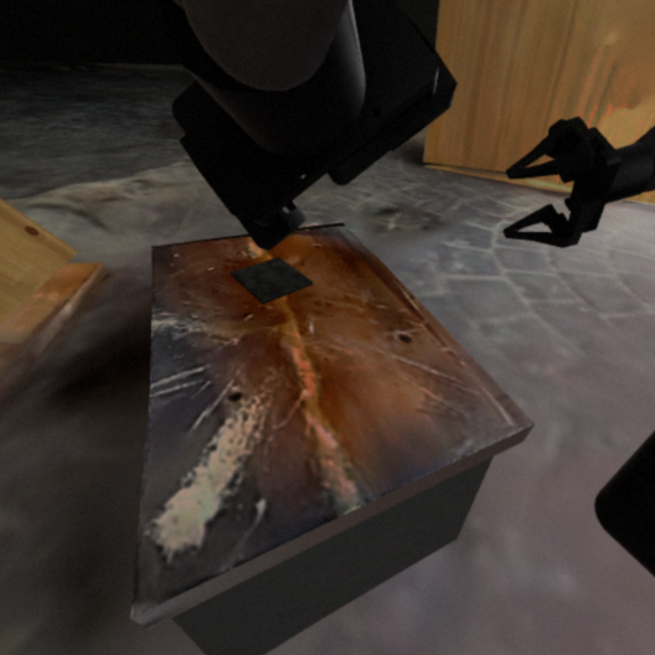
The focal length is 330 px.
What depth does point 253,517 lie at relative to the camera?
0.164 m

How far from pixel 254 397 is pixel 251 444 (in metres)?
0.034

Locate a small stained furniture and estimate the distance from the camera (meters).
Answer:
[302,500], 0.169 meters

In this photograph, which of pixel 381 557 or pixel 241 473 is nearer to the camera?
pixel 241 473

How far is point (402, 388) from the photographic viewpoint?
0.220 m

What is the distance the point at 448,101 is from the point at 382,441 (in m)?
0.181

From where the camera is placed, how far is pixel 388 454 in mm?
184

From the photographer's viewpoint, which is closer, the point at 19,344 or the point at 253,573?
the point at 253,573

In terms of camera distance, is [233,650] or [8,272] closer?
[233,650]

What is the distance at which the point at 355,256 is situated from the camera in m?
0.366

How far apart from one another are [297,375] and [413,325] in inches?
4.20

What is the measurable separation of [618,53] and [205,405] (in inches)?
59.20

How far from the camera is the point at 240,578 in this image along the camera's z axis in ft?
0.521

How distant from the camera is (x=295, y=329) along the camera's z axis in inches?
10.70

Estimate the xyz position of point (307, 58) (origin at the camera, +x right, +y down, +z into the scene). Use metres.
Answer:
(-0.004, -0.070, 0.089)

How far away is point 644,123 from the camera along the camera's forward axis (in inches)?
38.44

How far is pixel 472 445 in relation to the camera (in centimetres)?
18.5

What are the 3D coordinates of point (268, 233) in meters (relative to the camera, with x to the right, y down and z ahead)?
(-0.029, -0.049, 0.182)
